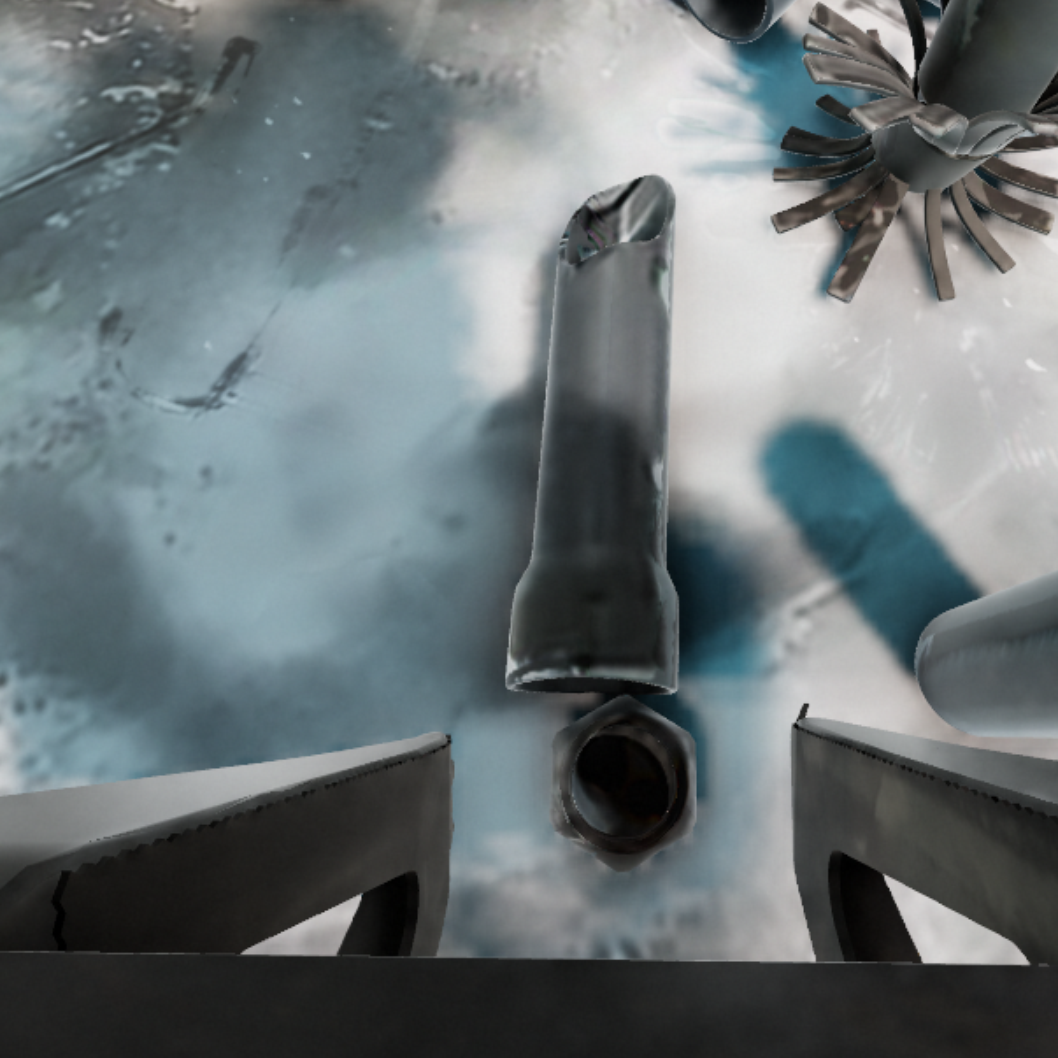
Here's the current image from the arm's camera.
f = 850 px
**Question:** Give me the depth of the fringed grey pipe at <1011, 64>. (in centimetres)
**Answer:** About 13.2 centimetres.

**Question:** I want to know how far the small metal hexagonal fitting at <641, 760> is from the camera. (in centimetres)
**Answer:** Around 14.3 centimetres.

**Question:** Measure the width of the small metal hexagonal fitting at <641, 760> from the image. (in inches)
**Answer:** Something like 0.9 inches.

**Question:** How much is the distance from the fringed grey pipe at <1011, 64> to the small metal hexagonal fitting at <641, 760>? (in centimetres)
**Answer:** Just about 12.7 centimetres.

